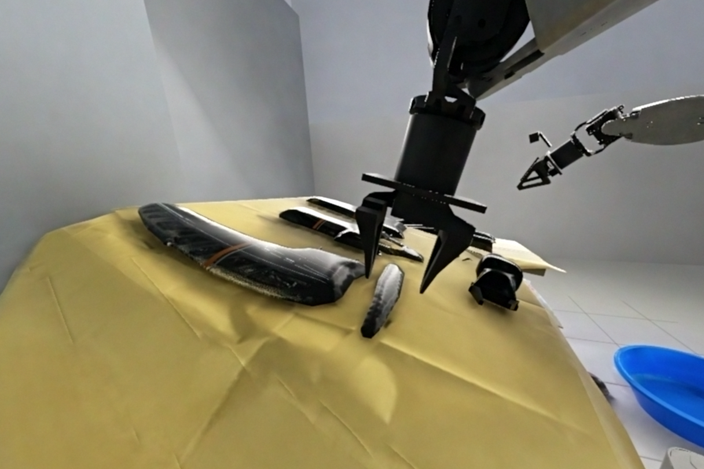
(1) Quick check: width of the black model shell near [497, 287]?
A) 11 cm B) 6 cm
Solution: B) 6 cm
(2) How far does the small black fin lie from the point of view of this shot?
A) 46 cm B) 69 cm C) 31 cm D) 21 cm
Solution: D) 21 cm
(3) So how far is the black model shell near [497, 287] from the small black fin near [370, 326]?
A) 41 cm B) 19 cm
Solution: B) 19 cm
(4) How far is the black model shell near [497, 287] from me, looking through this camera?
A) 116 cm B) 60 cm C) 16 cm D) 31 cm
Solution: D) 31 cm
